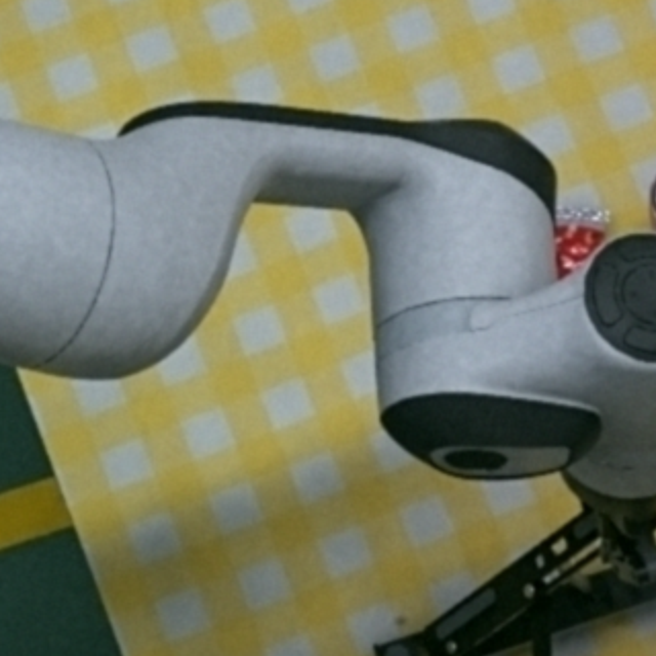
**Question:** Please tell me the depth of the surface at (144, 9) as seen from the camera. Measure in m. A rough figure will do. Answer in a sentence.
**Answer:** Along the camera's viewing axis, the surface at (144, 9) is 2.3 m out.

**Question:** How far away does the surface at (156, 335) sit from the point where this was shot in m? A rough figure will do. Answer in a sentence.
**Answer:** Looking through the camera, the surface at (156, 335) is about 1.6 m away.

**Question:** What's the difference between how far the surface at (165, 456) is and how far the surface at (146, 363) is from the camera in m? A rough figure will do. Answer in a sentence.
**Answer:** The front-to-back separation from the surface at (146, 363) back to the surface at (165, 456) is 0.6 m.

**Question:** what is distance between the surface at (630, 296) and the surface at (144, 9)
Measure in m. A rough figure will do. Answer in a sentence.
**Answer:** The actual distance between the surface at (630, 296) and the surface at (144, 9) is close to 0.7 m.

